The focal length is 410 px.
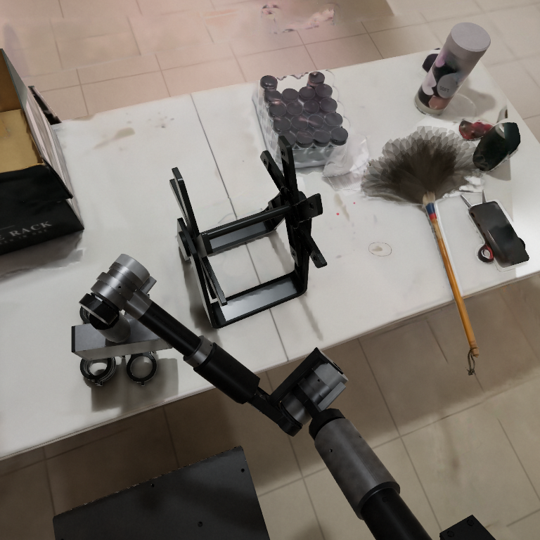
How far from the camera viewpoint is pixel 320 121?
102.1 cm

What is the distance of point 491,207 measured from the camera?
3.502 feet

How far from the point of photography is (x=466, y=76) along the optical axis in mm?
1062

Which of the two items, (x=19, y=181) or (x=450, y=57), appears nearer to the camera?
(x=19, y=181)

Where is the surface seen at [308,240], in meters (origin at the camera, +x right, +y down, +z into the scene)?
(0.069, -0.053, 0.749)

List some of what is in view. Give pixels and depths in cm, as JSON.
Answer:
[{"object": "small clear plastic bag", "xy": [331, 168], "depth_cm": 106.6}, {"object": "feather duster", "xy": [407, 161], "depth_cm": 102.4}, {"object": "dark phone", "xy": [486, 218], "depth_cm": 105.2}, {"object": "tall patterned cylinder", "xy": [462, 41], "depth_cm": 98.8}]

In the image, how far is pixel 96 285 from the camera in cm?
56.1

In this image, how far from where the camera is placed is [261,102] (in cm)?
108.7

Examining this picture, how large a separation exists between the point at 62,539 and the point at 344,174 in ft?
3.841

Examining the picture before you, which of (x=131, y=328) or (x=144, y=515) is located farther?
(x=144, y=515)

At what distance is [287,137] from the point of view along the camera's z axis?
0.987 meters

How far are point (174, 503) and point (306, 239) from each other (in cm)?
80.2

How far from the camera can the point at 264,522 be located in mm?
1089

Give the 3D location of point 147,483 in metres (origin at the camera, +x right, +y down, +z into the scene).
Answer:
(-0.325, 0.565, 1.097)

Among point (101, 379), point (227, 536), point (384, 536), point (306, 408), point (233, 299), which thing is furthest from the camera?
point (227, 536)

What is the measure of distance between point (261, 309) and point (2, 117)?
2.359 ft

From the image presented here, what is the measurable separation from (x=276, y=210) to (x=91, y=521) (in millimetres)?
928

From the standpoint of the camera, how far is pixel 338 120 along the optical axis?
1027mm
